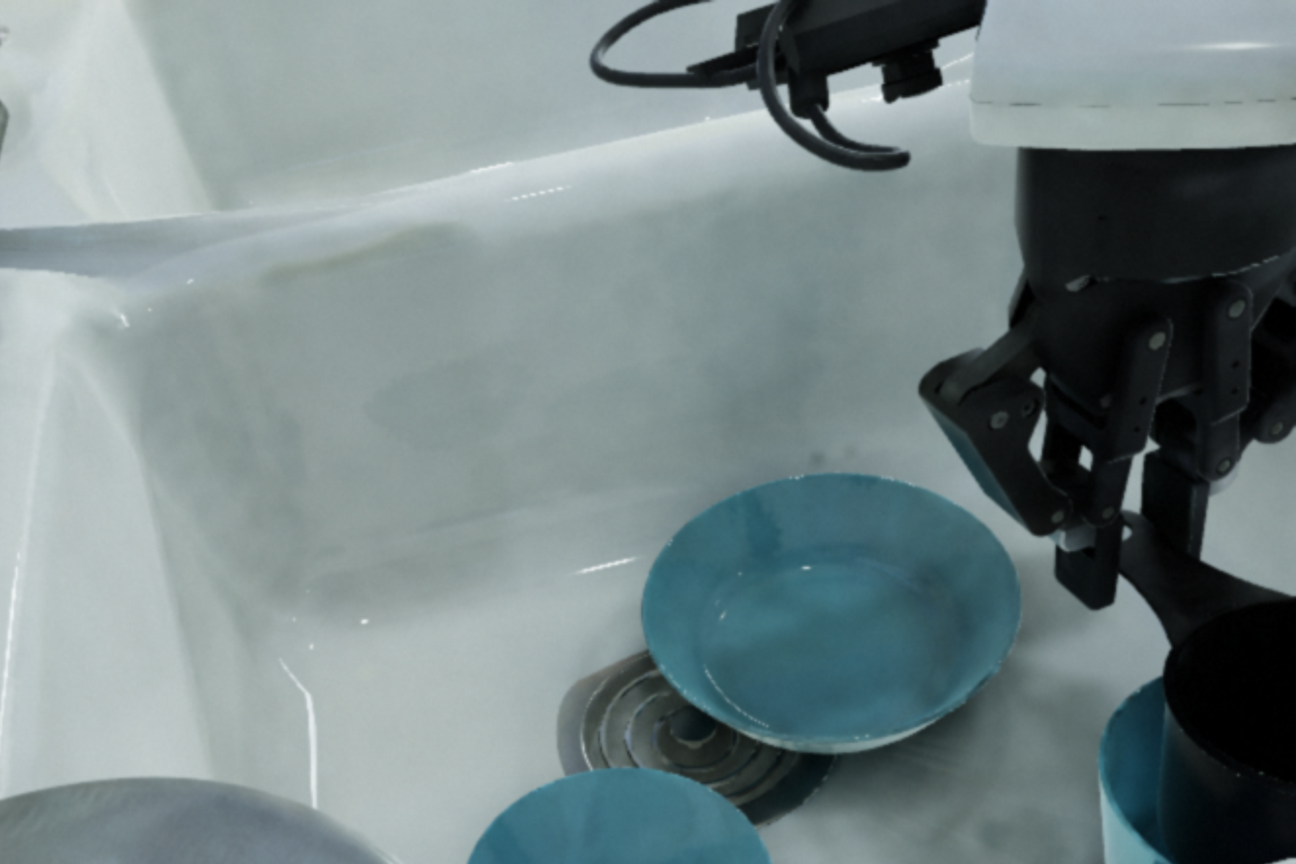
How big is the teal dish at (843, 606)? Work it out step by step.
Physical size ≈ 14.2 cm
Edge pixels: (641, 612), (1021, 612)
Size in the image = 1021 − 641 = 380 px
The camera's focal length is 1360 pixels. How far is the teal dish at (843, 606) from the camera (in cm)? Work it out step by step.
Depth = focal length × physical size / size in the image = 1360 × 14.2 / 380 = 50.8 cm
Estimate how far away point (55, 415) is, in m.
0.411
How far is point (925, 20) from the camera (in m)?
0.374
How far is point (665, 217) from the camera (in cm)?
53.8
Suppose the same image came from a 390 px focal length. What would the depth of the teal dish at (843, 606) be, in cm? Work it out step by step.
Depth = focal length × physical size / size in the image = 390 × 14.2 / 380 = 14.6 cm
